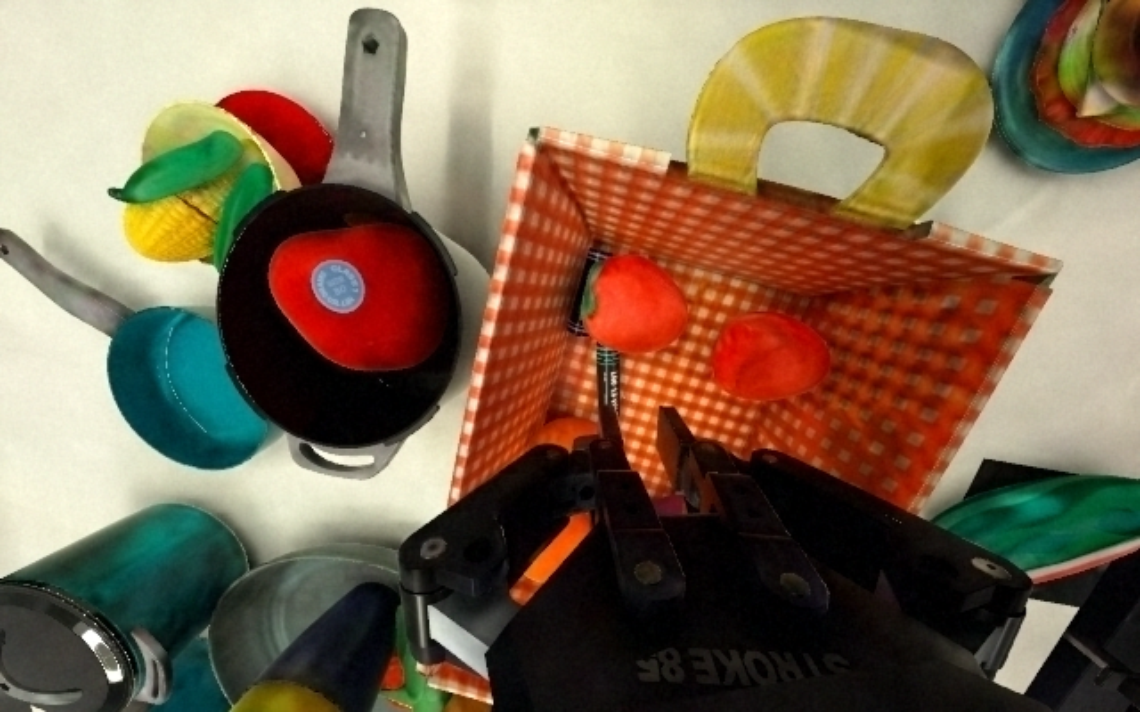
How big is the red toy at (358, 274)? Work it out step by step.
Physical size ≈ 7.8 cm
Edges: (358, 213), (358, 369)
Size in pixels = 369 − 213 = 156 px
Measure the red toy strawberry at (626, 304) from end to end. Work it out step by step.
Physical size ≈ 5.0 cm
Edges: (582, 304), (687, 304)
Size in pixels = 687 − 582 = 105 px
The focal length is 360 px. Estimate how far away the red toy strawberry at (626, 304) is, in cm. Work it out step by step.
Distance from the camera = focal length × physical size ÷ size in pixels = 360 × 5.0 ÷ 105 = 17.1 cm
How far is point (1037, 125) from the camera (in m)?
0.181
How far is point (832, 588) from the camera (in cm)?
7.2
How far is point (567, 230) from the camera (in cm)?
16.0
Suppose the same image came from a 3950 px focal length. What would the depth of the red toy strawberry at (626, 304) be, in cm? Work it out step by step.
Distance from the camera = focal length × physical size ÷ size in pixels = 3950 × 5.0 ÷ 105 = 188.1 cm
